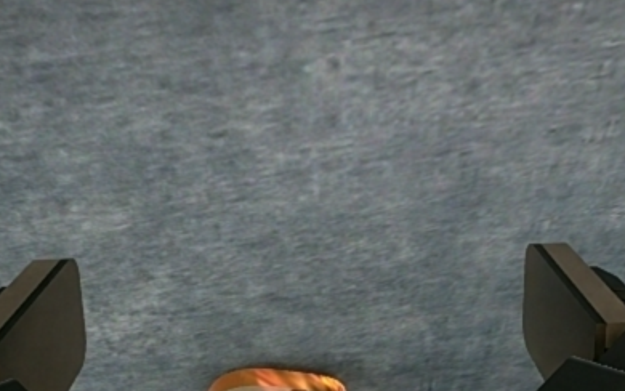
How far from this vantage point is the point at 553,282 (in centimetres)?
12.9

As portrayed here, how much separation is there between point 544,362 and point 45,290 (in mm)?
87

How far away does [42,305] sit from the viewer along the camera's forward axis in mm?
128

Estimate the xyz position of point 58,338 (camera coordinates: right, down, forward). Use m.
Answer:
(-0.044, 0.025, 0.135)

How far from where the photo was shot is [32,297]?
0.413 feet

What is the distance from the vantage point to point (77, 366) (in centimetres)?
14.6

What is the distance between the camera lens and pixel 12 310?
121 millimetres

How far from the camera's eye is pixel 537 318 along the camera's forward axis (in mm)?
139

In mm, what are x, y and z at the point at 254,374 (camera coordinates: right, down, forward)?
(-25, 77, 336)

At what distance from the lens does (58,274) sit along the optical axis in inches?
5.34

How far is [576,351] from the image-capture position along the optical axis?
0.119 metres

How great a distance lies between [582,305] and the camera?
11.5 cm

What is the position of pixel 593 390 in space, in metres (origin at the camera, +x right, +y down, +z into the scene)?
(0.030, 0.021, 0.082)
